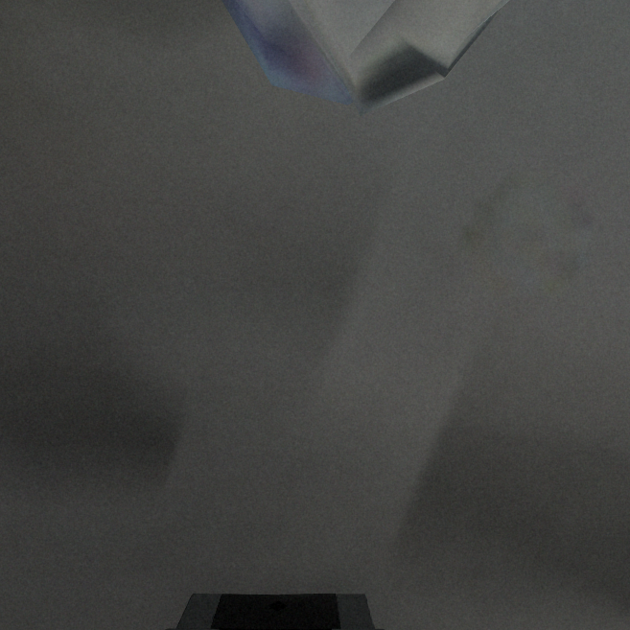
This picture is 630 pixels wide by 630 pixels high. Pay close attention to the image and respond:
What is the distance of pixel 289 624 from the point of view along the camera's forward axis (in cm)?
9.9

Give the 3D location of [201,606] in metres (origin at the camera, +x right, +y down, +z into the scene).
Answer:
(-0.018, 0.046, 0.105)

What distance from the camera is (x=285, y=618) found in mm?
101

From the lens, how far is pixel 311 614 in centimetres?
10.3

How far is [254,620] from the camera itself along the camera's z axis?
3.94 inches

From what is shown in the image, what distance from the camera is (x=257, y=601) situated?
108mm

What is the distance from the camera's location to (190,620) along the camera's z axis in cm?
9.9

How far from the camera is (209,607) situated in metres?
0.105

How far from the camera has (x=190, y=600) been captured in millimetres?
107

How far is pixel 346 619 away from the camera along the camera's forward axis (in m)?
0.100
